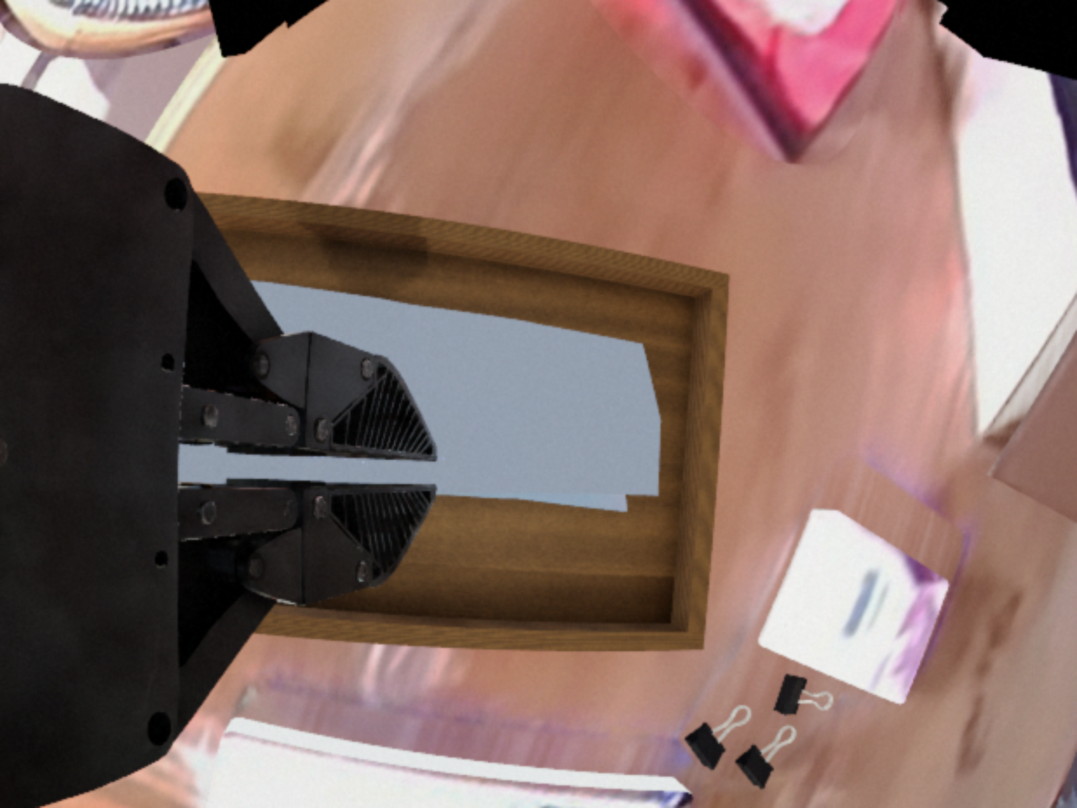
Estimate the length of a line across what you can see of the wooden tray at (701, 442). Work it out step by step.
True span ≈ 14.4 cm
Edge pixels: (688, 631), (713, 289)
Span in pixels = √((713 - 688)² + (631 - 289)²) = 343 px
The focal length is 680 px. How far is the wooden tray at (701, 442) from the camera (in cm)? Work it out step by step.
Distance from the camera = focal length · true span / span in pixels = 680 · 14.4 / 343 = 28.5 cm
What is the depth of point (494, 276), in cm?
26.7
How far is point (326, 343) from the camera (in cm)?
13.3
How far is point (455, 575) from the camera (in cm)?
25.6
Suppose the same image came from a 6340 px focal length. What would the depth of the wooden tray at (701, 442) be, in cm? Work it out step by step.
Distance from the camera = focal length · true span / span in pixels = 6340 · 14.4 / 343 = 266.2 cm
